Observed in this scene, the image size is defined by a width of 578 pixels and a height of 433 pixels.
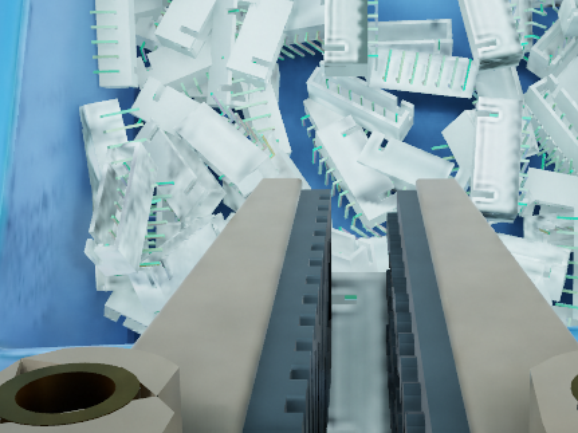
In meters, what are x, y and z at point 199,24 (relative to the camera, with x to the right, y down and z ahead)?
(-0.016, -0.035, 0.186)

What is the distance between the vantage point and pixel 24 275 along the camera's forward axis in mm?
142

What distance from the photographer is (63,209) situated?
0.158 m

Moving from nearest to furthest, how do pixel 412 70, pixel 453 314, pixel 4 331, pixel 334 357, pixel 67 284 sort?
1. pixel 453 314
2. pixel 334 357
3. pixel 4 331
4. pixel 67 284
5. pixel 412 70

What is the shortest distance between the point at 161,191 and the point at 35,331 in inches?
1.69

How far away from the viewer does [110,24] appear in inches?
6.91

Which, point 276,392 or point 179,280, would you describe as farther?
point 179,280

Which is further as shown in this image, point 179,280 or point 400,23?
point 400,23

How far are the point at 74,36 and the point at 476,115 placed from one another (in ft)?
0.222

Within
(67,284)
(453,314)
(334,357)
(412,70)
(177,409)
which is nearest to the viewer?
(177,409)

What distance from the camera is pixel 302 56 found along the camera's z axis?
20.3cm

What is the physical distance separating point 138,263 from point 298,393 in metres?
0.105

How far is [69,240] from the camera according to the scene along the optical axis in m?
0.160

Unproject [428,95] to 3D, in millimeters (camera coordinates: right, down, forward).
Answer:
(28, -24, 199)

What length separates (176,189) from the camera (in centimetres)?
17.8

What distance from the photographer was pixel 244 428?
0.173ft

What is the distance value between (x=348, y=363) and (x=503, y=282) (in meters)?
0.037

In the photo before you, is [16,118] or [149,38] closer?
[16,118]

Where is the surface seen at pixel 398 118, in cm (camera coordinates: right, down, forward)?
(2.1, -1.8, 19.0)

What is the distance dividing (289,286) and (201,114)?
0.369ft

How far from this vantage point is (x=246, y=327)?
0.210ft

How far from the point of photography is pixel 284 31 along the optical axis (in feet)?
0.619
